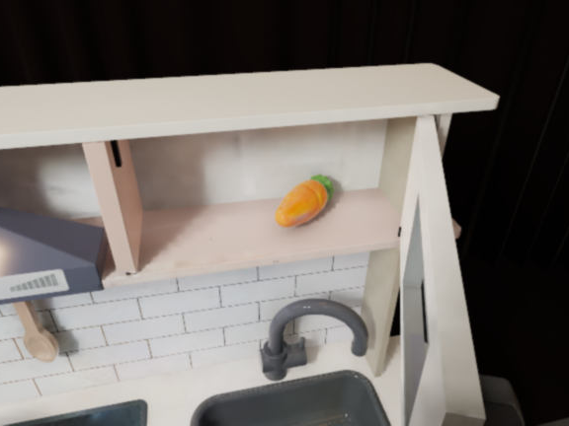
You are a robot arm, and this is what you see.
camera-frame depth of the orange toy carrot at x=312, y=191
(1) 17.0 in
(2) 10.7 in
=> 1
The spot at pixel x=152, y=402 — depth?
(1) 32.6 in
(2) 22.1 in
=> 2
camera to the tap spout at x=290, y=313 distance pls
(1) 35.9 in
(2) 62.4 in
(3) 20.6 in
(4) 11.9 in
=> 3
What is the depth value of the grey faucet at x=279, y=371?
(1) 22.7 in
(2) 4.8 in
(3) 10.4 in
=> 1
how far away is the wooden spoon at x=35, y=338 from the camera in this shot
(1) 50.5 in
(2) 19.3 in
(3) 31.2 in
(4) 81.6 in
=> 2
